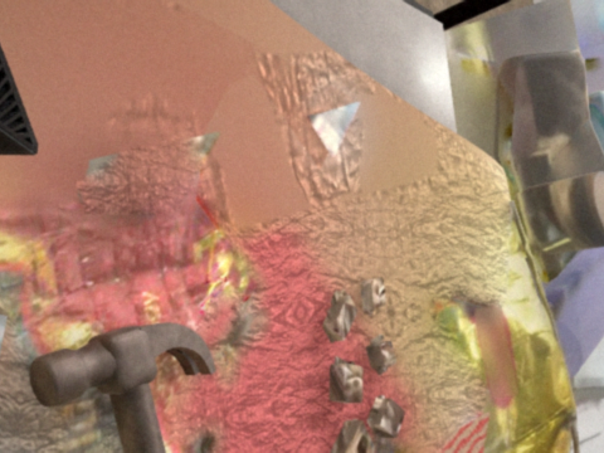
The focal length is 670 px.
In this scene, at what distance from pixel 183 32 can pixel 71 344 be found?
0.763 feet

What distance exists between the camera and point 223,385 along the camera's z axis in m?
0.43

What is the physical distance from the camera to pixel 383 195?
0.60 metres

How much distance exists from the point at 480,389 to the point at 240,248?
286 mm

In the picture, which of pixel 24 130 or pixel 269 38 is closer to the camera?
pixel 24 130

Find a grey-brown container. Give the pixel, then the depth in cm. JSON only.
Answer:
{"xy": [581, 198], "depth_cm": 77.0}

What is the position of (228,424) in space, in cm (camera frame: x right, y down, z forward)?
(-4.8, 12.9, 43.2)

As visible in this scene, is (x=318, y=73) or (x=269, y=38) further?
(x=318, y=73)

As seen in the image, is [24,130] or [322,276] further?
[322,276]

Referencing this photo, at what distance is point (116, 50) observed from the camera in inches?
16.63

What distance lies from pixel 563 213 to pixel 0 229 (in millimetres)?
634

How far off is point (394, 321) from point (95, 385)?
301mm

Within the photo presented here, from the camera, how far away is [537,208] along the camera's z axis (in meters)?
0.80

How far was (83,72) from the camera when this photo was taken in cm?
40.1

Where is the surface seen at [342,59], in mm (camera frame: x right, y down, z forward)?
(36, -148, 595)

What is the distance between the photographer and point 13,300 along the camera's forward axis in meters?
0.34

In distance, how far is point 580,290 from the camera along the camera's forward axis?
77.4 centimetres

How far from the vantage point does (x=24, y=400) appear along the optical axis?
33.7cm

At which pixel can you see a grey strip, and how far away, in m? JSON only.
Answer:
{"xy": [583, 394], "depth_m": 0.872}
